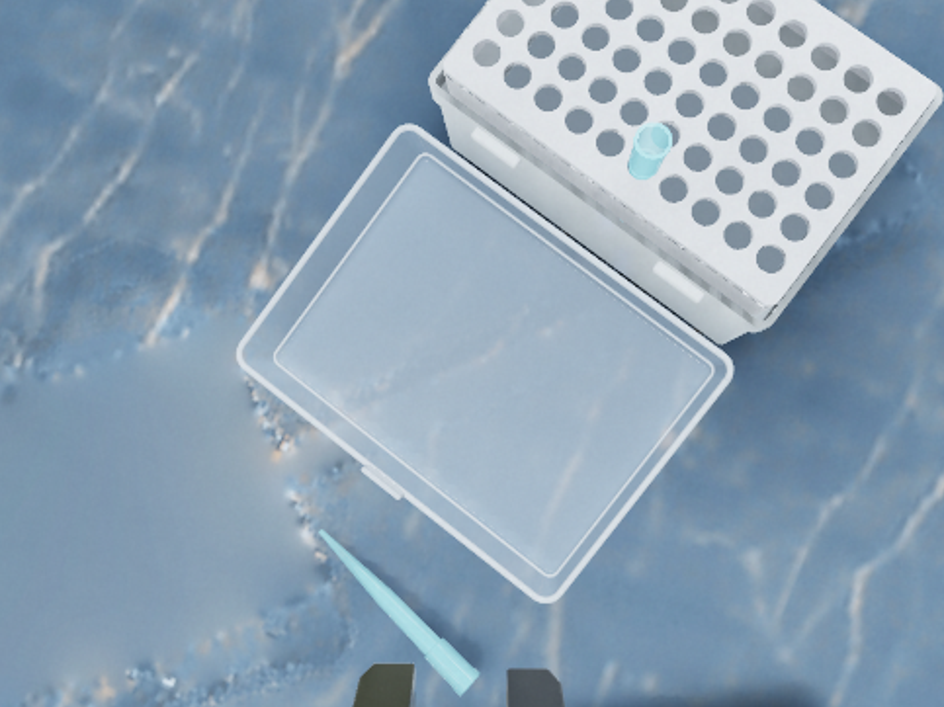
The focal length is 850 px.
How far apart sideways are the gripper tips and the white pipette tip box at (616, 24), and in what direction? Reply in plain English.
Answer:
It's 1.6 inches right.
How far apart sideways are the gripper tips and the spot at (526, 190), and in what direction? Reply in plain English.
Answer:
It's 0.7 inches right.
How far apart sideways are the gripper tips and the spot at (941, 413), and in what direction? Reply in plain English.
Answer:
It's 6.0 inches right.
